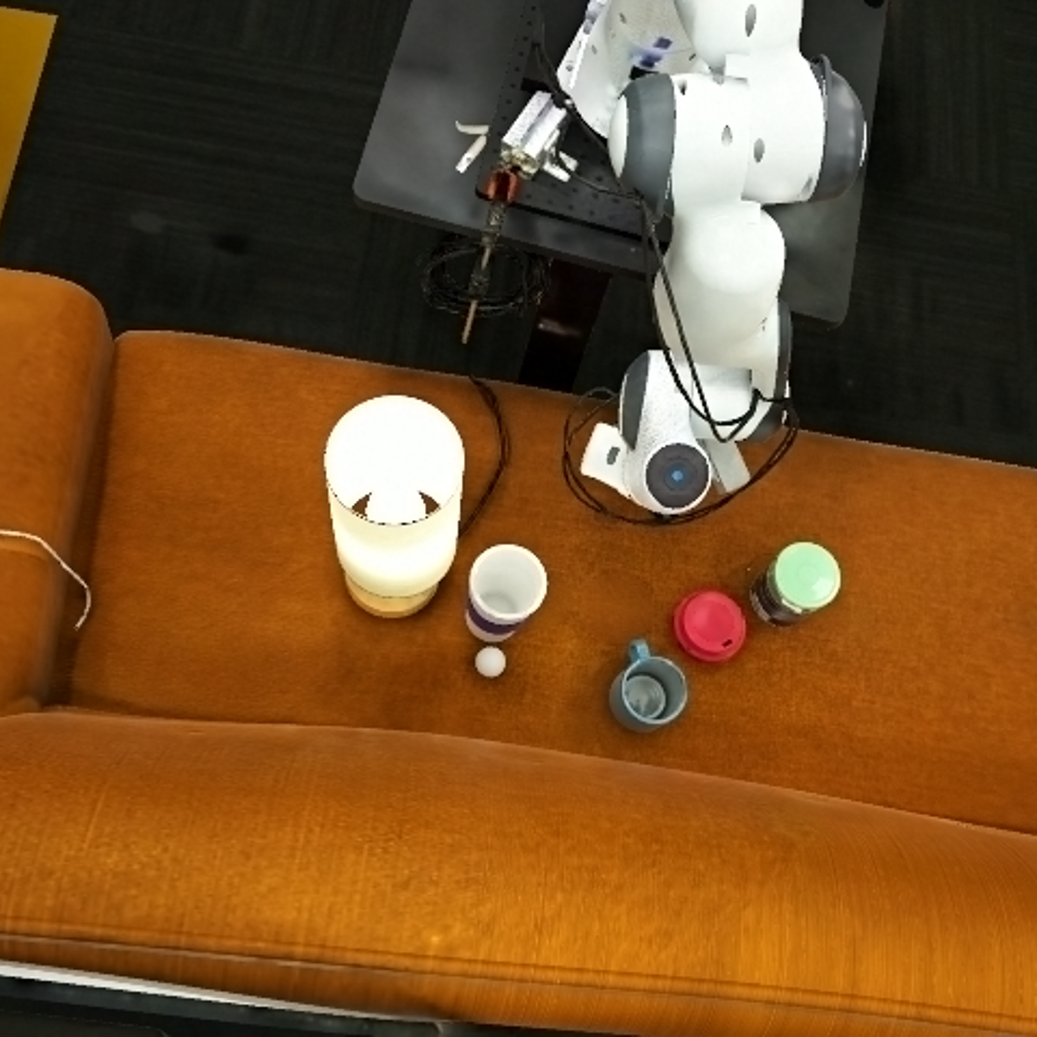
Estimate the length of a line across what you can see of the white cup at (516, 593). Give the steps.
True span ≈ 9.3 cm
Edges: (466, 593), (546, 593)
Apparent span = 546 − 466 = 80 px
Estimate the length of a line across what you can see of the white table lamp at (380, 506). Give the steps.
True span ≈ 13.4 cm
Edges: (331, 506), (460, 506)
Apparent span = 460 − 331 = 129 px
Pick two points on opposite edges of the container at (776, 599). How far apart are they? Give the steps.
True span ≈ 8.1 cm
Edges: (756, 574), (796, 624)
Apparent span = √((796 − 756)² + (624 − 574)²) = 64 px
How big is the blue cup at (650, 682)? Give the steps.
True span ≈ 10.1 cm
Edges: (620, 723), (668, 661)
Apparent span = √((668 − 620)² + (723 − 661)²) = 78 px
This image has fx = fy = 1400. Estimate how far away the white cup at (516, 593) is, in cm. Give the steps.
Depth = focal length × true span / apparent span = 1400 × 9.3 / 80 = 162.8 cm
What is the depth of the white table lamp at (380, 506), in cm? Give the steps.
Depth = focal length × true span / apparent span = 1400 × 13.4 / 129 = 145.4 cm
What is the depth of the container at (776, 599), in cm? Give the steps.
Depth = focal length × true span / apparent span = 1400 × 8.1 / 64 = 177.2 cm
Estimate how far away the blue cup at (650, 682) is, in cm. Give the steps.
Depth = focal length × true span / apparent span = 1400 × 10.1 / 78 = 181.3 cm
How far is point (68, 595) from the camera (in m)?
1.73
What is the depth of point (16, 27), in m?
2.55
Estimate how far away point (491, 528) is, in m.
1.82
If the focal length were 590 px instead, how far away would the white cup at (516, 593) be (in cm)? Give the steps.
Depth = focal length × true span / apparent span = 590 × 9.3 / 80 = 68.6 cm
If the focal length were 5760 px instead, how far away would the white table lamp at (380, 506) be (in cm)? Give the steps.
Depth = focal length × true span / apparent span = 5760 × 13.4 / 129 = 598.3 cm
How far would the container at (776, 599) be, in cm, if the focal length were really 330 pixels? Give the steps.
Depth = focal length × true span / apparent span = 330 × 8.1 / 64 = 41.8 cm
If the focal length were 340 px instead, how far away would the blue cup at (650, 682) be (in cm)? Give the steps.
Depth = focal length × true span / apparent span = 340 × 10.1 / 78 = 44.0 cm
